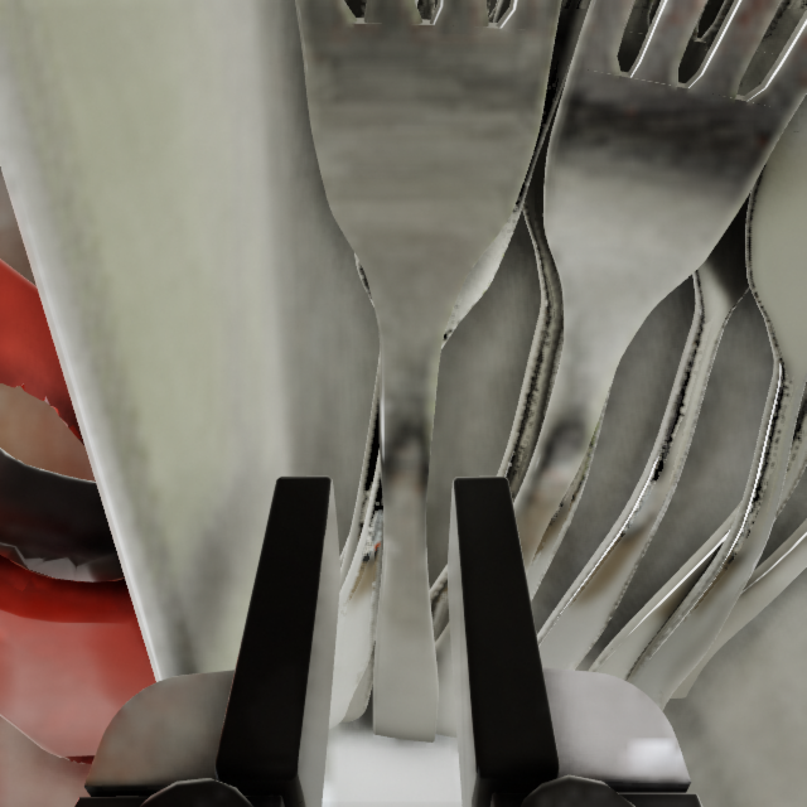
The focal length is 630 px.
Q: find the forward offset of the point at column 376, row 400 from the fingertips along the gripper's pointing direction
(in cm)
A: 1.3 centimetres
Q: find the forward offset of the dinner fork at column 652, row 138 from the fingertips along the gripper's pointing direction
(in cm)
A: 1.2 centimetres
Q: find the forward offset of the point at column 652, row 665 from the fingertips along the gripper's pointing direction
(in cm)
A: 1.7 centimetres
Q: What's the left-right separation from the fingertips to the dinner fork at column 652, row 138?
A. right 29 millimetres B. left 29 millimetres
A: A
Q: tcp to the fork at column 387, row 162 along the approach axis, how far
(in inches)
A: 0.3 inches
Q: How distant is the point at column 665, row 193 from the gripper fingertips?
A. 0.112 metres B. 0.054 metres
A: B
